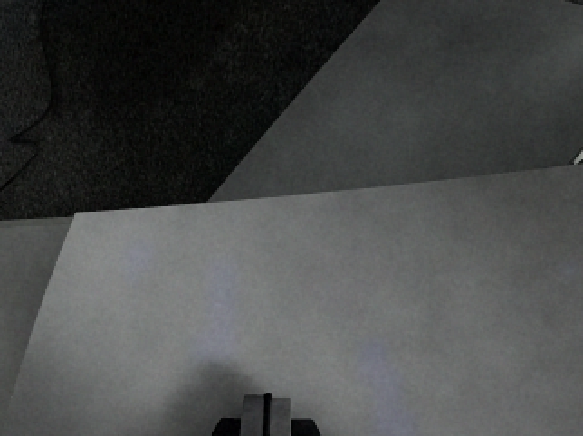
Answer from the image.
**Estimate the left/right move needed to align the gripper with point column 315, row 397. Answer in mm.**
13 mm right.

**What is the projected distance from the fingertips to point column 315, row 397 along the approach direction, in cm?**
Approx. 1.5 cm.

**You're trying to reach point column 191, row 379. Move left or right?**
Left, judging by the image.

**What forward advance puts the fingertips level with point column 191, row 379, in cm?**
2.1 cm ahead.

